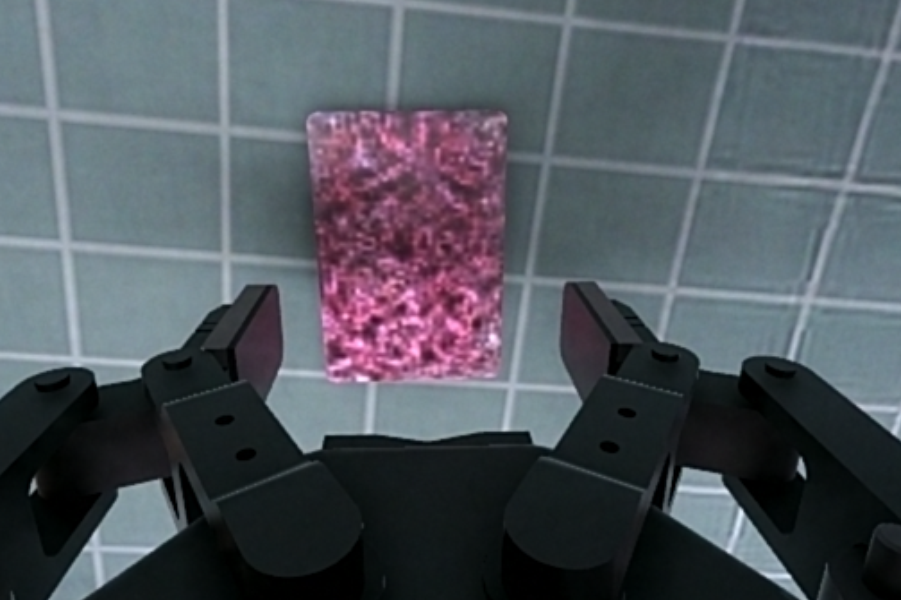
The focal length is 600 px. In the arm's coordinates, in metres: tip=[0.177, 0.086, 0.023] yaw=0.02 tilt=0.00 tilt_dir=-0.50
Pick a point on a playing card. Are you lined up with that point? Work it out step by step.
Playing card: pixel (445, 224)
Spot straight below the gripper: (420, 272)
Gap right in the image: about 0.007 m
Gap up in the image: about 0.016 m
Image right, in the arm's axes = (cos(yaw), sin(yaw)) = (cos(0.02), sin(0.02)) = (1.000, 0.020)
Image up, in the arm's axes = (-sin(yaw), cos(yaw)) = (-0.020, 1.000)
Move = gap right * image right + gap up * image up = 0.007 * (1.000, 0.020) + 0.016 * (-0.020, 1.000) = (0.007, 0.016) m
Goal = tip + move = (0.177, 0.086) + (0.007, 0.016) = (0.184, 0.102) m
Length of the move = sqrt(0.007^2 + 0.016^2) = 0.017 m
Lined up (within 0.02 m)? 0.017 < 0.02, so yes
